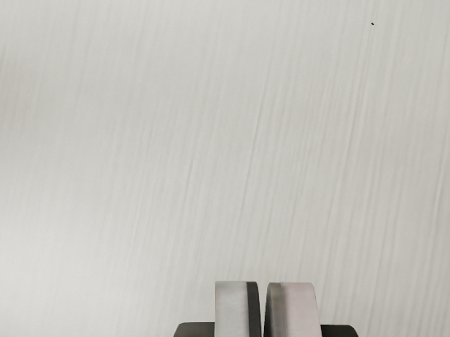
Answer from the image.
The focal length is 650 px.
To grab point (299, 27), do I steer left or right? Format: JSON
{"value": "right"}
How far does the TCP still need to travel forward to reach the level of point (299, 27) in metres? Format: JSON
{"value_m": 0.188}
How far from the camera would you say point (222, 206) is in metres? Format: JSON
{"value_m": 0.275}
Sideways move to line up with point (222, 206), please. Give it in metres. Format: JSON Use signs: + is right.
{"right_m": -0.004}
